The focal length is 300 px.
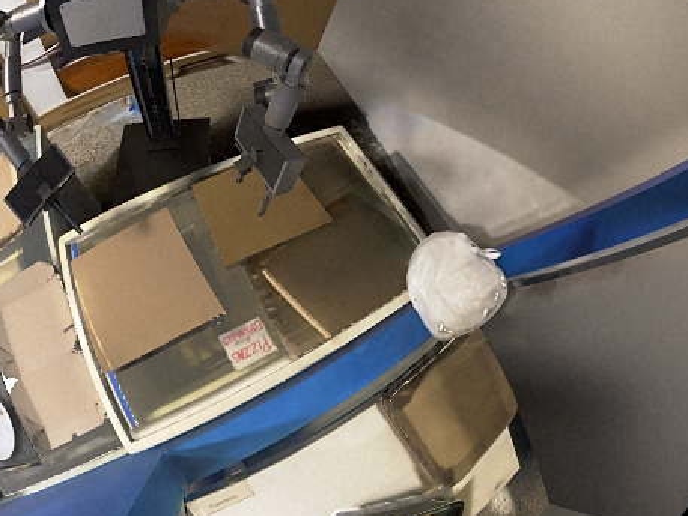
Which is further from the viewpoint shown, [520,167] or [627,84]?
[520,167]

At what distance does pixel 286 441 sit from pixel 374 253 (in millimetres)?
602

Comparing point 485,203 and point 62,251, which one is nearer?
point 62,251

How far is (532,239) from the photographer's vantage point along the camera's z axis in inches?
29.87

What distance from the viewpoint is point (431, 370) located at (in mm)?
753

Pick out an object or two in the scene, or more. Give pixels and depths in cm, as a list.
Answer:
- white plastic bag (450, 265): 72.9 cm
- flat box blank (42, 370): 50.0 cm
- brown cardboard box (143, 270): 61.4 cm

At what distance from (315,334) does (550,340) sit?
165.8 cm

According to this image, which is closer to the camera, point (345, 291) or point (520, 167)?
point (345, 291)

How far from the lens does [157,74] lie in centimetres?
87.2

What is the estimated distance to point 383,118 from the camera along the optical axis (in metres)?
2.023

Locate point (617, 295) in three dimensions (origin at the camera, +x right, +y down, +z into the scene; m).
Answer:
(1.406, 0.209, 1.091)

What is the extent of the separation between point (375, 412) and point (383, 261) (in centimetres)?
43.7

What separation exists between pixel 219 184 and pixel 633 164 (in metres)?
1.613

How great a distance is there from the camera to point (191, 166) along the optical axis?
130.3 centimetres

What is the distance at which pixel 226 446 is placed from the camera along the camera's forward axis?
0.566m

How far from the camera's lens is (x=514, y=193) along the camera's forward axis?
1.447m

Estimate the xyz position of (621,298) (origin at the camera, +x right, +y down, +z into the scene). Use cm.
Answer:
(142.1, 22.5, 107.8)

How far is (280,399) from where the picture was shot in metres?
0.639
